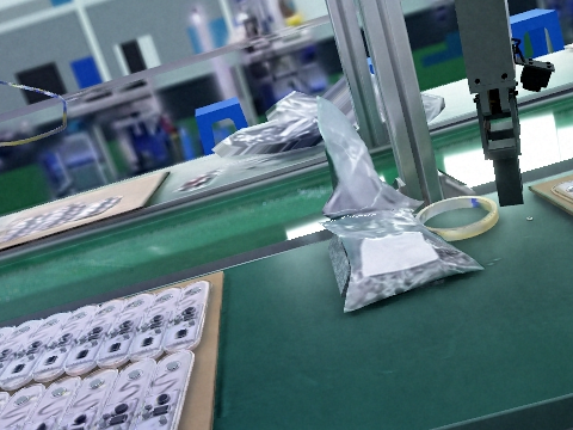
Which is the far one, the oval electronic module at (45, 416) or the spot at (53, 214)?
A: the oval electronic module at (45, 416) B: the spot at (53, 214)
B
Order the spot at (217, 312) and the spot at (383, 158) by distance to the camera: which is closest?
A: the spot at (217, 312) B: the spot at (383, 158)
A
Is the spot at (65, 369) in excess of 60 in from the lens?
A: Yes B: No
B
